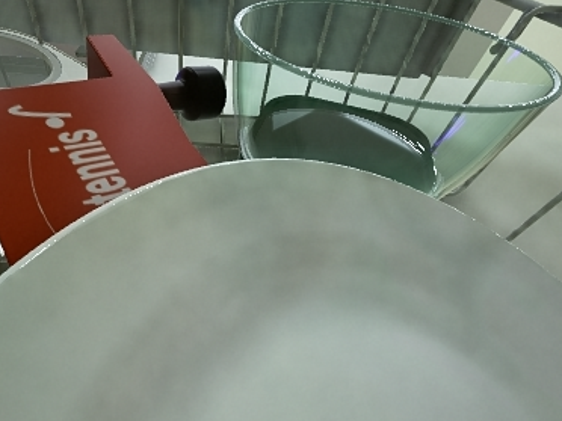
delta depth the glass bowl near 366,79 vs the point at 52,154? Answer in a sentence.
It's 16.9 cm farther away.
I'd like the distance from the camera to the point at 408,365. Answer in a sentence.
The point at 408,365 sits about 10.6 cm away.
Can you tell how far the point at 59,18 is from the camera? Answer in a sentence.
I'd estimate 22.2 cm.
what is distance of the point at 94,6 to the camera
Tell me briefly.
Around 22.5 cm.
